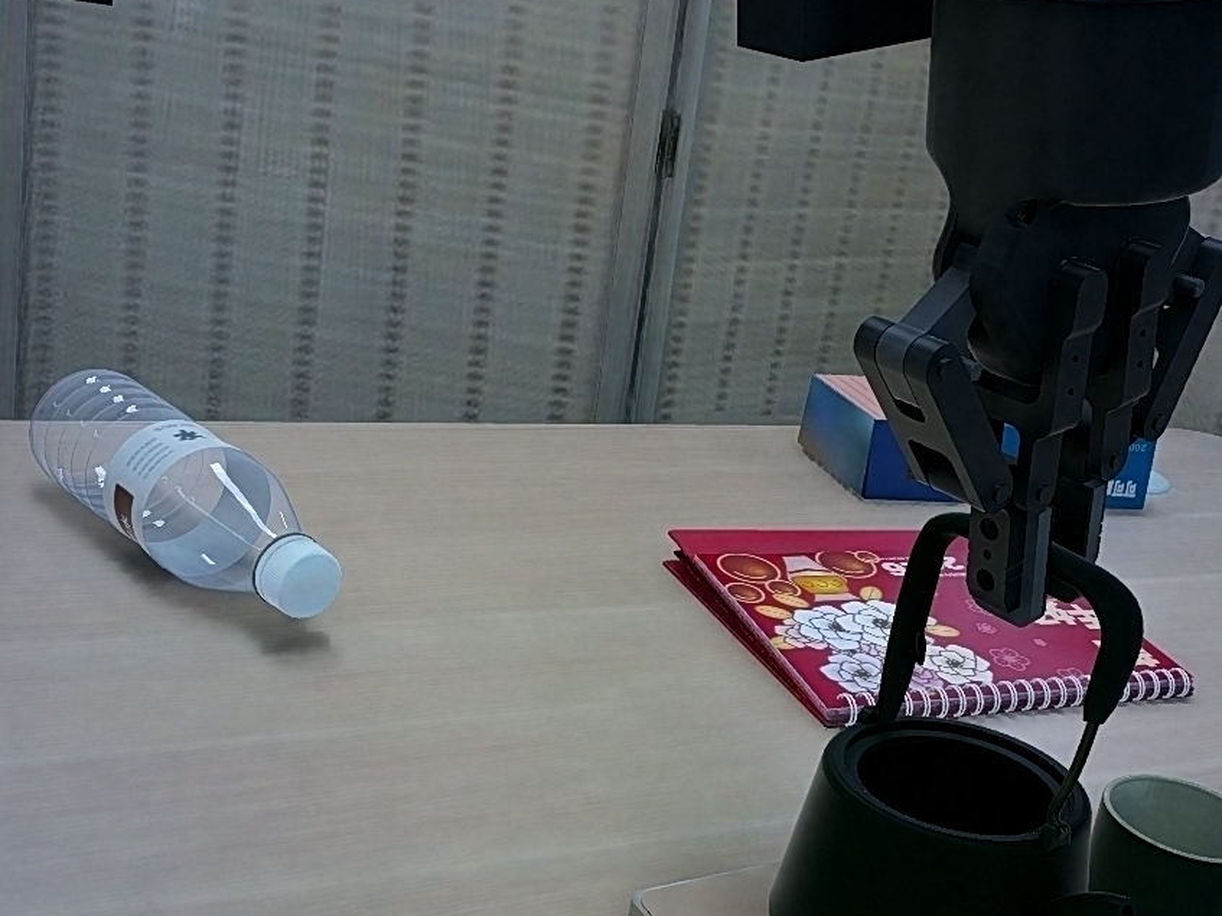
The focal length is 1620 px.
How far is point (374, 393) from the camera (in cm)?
122.5
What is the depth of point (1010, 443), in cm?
100.1
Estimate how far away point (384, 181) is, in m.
1.174
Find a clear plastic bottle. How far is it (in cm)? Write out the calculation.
Pixel: (110, 426)
Endpoints: (126, 535), (208, 431)
Apparent size = √((208 - 126)² + (535 - 431)²) = 132 px
Actual size ≈ 5.7 cm
Depth = focal length × actual size / apparent size = 1620 × 5.7 / 132 = 70.0 cm
